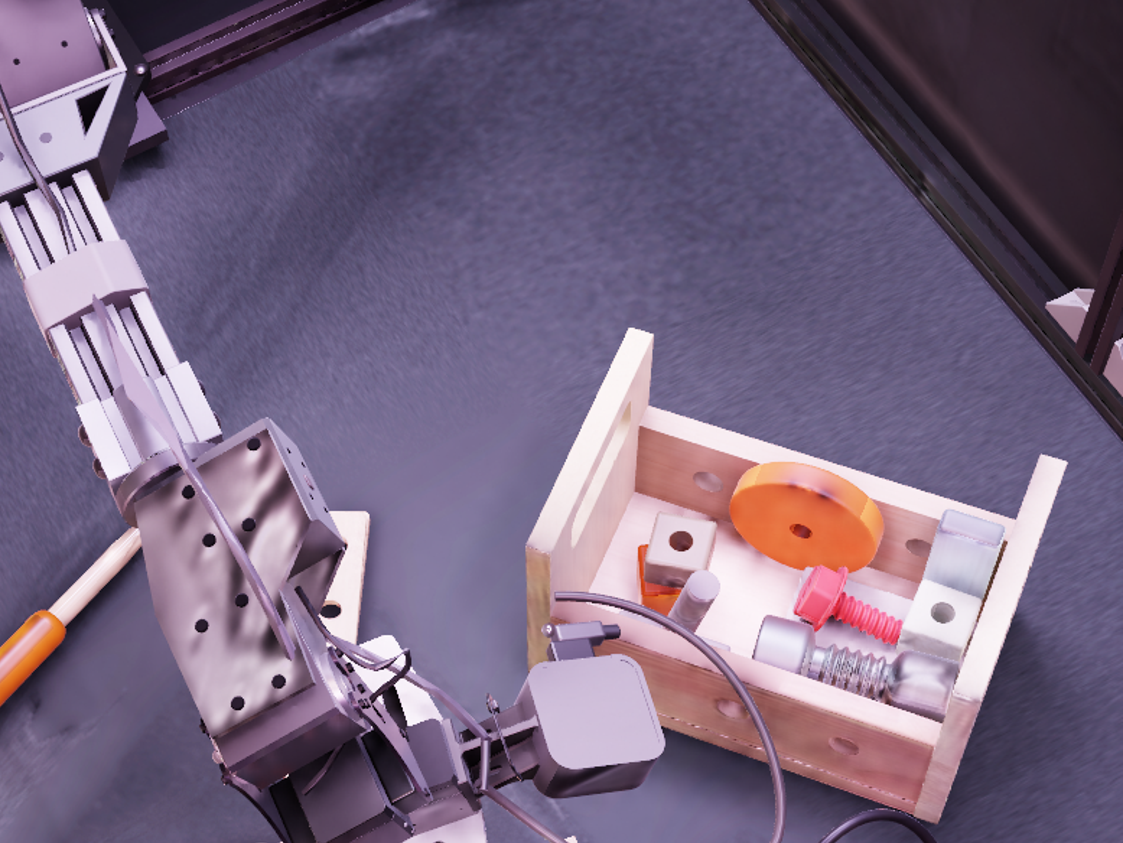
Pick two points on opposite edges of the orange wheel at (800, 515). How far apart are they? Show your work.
Real span ~ 7.1 cm
Edge pixels: (735, 489), (878, 546)
Span in pixels = sqrt((878 - 735)**2 + (546 - 489)**2) = 154 px
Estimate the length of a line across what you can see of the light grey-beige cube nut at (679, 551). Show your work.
Real span ~ 3.4 cm
Edge pixels: (672, 587), (686, 517)
Span in pixels = sqrt((686 - 672)**2 + (587 - 517)**2) = 71 px
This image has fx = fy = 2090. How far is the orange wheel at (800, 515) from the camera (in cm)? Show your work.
Depth = focal length * real span / span in pixels = 2090 * 7.1 / 154 = 96.4 cm
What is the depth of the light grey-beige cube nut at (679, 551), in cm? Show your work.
Depth = focal length * real span / span in pixels = 2090 * 3.4 / 71 = 100.1 cm
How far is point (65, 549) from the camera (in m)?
1.076
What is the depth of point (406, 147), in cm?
117.6
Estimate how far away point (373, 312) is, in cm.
112.7
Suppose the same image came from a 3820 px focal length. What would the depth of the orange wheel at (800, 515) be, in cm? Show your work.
Depth = focal length * real span / span in pixels = 3820 * 7.1 / 154 = 176.1 cm
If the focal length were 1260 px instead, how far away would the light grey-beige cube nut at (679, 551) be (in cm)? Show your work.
Depth = focal length * real span / span in pixels = 1260 * 3.4 / 71 = 60.3 cm
